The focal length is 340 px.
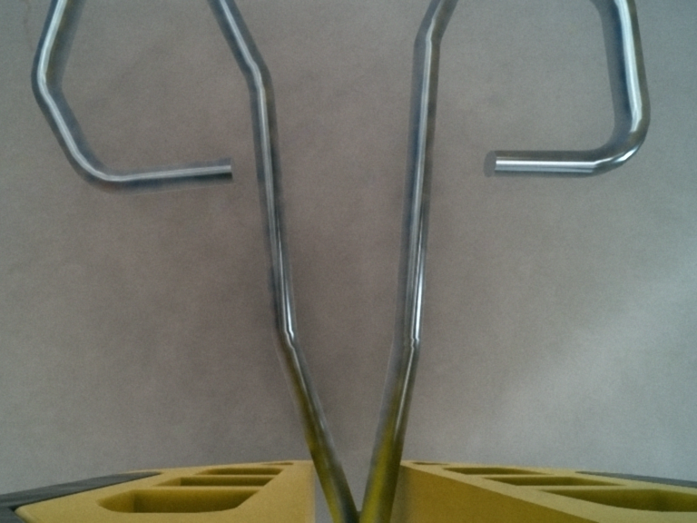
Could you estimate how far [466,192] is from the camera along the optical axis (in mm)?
121

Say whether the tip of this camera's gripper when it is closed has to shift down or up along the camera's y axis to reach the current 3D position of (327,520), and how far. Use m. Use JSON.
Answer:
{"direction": "down", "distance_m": 0.036}

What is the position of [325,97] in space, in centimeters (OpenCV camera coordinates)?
(-1.0, -6.0, 12.3)

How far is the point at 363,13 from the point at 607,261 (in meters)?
0.12

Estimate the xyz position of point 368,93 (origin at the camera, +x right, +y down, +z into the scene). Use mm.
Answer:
(6, -61, 124)

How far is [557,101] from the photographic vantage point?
125 millimetres

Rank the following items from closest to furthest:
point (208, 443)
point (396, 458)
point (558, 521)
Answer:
point (558, 521) < point (396, 458) < point (208, 443)

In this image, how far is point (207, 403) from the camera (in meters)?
0.11

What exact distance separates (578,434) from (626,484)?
9.3cm

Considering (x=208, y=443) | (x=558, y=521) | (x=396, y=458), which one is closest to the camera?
(x=558, y=521)

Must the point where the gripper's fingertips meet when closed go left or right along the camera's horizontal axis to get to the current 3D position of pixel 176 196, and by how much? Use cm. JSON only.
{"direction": "left", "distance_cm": 6.4}

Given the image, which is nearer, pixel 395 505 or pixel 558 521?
pixel 558 521

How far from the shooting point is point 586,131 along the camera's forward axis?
0.12 m

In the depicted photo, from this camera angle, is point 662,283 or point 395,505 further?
point 662,283

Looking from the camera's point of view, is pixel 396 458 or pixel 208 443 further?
pixel 208 443

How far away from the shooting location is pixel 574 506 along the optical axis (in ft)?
0.08

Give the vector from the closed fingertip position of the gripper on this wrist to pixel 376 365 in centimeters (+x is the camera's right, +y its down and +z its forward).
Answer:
(0.9, -1.3, 4.5)

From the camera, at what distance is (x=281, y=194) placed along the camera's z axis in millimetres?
60

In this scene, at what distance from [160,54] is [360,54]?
0.08 meters

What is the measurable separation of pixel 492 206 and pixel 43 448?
18.0cm

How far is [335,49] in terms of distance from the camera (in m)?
0.12

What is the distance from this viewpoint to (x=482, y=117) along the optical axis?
0.12 m

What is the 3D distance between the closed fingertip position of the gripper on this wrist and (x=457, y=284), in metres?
0.07

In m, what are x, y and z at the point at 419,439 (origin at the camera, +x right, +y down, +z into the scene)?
(0.022, 0.057, 0.113)

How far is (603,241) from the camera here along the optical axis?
4.75 inches

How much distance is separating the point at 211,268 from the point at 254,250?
0.055 ft

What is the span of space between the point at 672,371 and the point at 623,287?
0.03 meters
